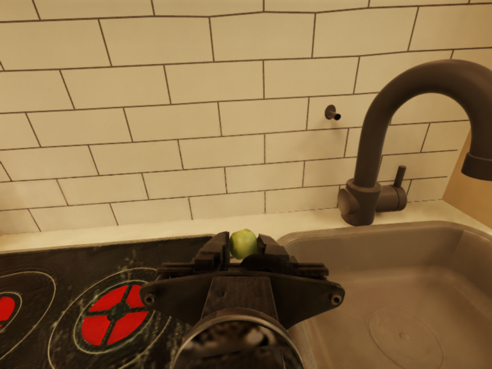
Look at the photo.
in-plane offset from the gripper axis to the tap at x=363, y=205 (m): 0.136 right and 0.021 up
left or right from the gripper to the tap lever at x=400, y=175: right
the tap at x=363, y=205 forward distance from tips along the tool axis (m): 0.078
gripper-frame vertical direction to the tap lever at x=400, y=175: up
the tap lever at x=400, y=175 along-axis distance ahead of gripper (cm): 8.3
